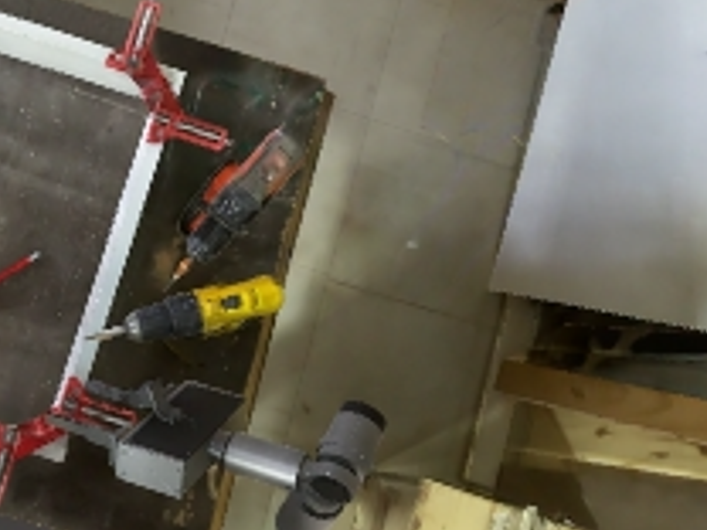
<question>Depth of the large white sheet @ (681, 205) from the viewer? In m, please. Answer in JSON.</question>
<answer>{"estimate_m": 2.51}</answer>
<question>Is pixel (192, 470) further away from the camera than pixel (22, 225)? Answer in JSON.</question>
<answer>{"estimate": false}</answer>
<question>At what distance from the camera does pixel (678, 103) appear? In m, please. Answer in JSON.</question>
<answer>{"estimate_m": 2.58}</answer>
<question>Looking at this photo, what's the depth of the yellow cordless drill @ (222, 317)? In m, please. Answer in JSON.</question>
<answer>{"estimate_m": 1.67}</answer>
<question>Which is further into the scene, pixel (555, 249) or pixel (76, 473)? Answer in JSON.</question>
<answer>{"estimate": "pixel (555, 249)"}</answer>
<question>How long would a straight line from the large white sheet @ (681, 205) to the yellow cordless drill @ (222, 317) be? In m, please. Answer in JSON.</question>
<answer>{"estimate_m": 1.12}</answer>
<question>distance from camera to pixel (406, 528)? In m, please. Answer in JSON.</question>
<answer>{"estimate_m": 2.57}</answer>
<question>Please report the distance between the lens and pixel (334, 1). In m, please. Answer in JSON.</question>
<answer>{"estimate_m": 2.91}</answer>
